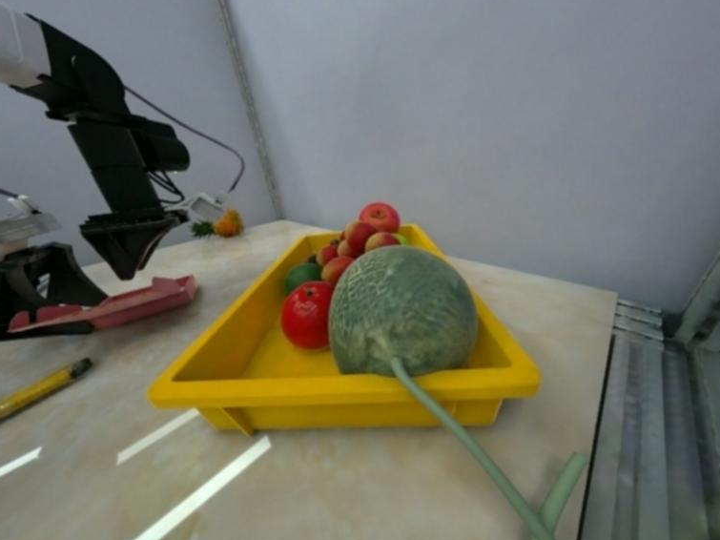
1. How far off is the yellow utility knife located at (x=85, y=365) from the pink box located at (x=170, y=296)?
12.9 centimeters
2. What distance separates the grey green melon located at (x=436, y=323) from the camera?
12.4 centimeters
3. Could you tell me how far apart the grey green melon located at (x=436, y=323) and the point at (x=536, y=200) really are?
32.2 centimeters
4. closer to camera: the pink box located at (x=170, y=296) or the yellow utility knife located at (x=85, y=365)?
the yellow utility knife
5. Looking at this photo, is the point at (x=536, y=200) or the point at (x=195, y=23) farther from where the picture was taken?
the point at (x=195, y=23)
